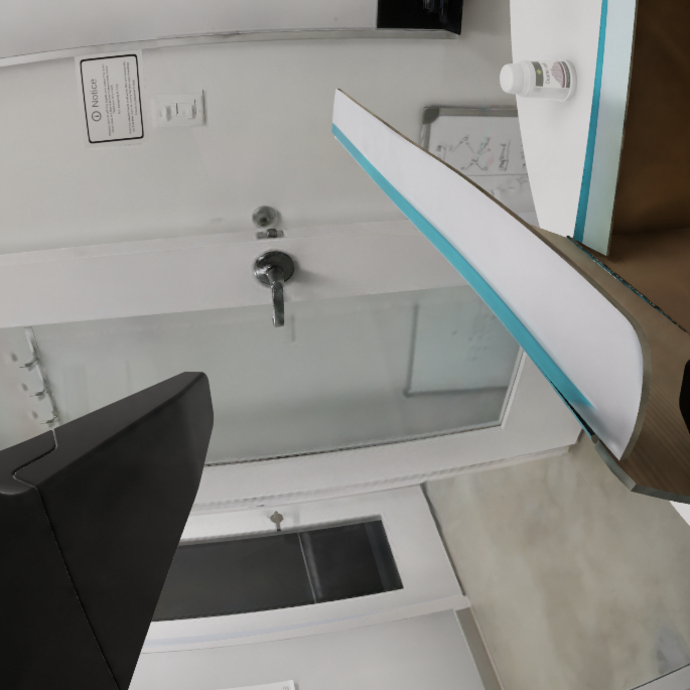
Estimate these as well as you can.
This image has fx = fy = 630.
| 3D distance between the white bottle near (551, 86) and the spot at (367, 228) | 781 mm |
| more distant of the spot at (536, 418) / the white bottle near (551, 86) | the spot at (536, 418) |
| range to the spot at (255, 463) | 1793 mm |
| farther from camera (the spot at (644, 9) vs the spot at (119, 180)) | the spot at (119, 180) |
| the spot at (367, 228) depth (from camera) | 1328 mm |
